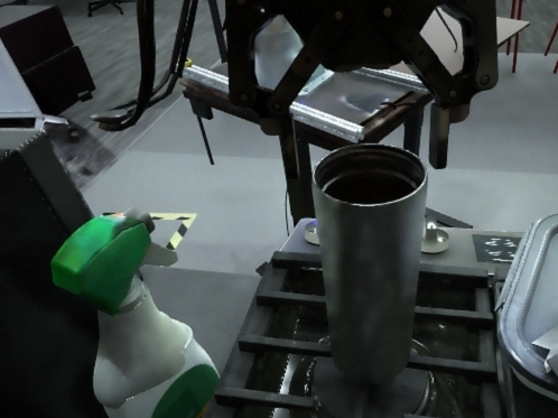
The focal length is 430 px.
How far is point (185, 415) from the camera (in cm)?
38.5
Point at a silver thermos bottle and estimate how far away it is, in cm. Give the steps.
Location: (364, 280)
Edges: (321, 263), (419, 263)
Apparent span = 419 − 321 = 98 px
Physical span ≈ 7.0 cm
Distance = focal length × physical span / apparent span = 430 × 7.0 / 98 = 30.7 cm
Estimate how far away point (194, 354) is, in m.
0.375
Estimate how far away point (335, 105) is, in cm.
96.7
